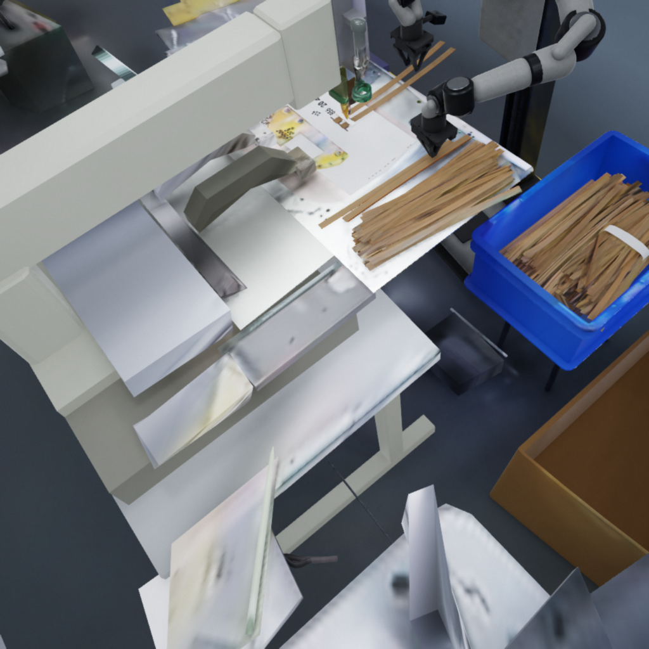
The depth of the brown stick at pixel (367,195) is one hundred fifty-four centimetres.
As for the spot at pixel (320,42) and the spot at pixel (539,109), the farther away is the spot at pixel (539,109).
Looking through the camera, the spot at pixel (31,171) is about one hundred sixteen centimetres away.
distance from the brown stick at pixel (367,195) to the spot at pixel (539,109) is roughly eighty-six centimetres
The estimated depth of the spot at pixel (56,191) from the camera is one hundred nineteen centimetres.
